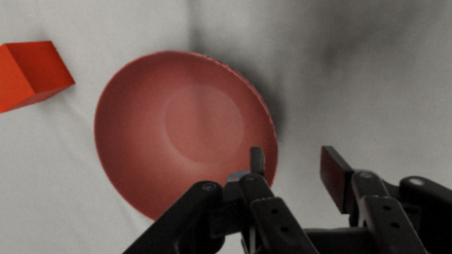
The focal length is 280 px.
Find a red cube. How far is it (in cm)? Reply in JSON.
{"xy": [23, 86], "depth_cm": 27.3}
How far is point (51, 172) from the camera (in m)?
0.37
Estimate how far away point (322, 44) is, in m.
0.26
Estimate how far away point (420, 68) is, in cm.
24.8
